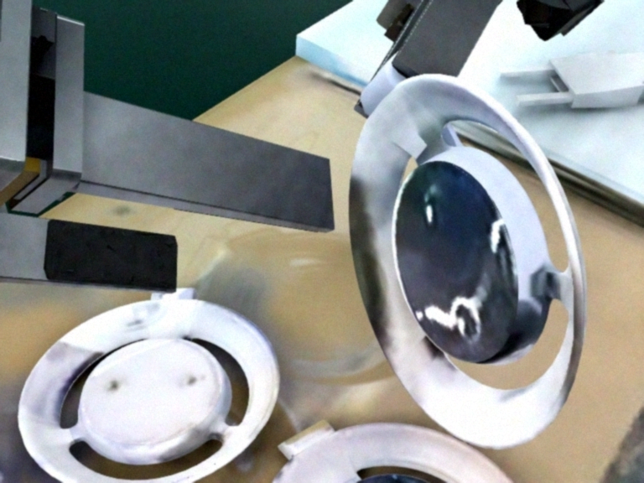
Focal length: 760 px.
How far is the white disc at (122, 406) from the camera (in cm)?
38.7
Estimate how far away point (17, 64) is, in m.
0.144
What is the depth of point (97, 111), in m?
0.184
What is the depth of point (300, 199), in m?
0.224
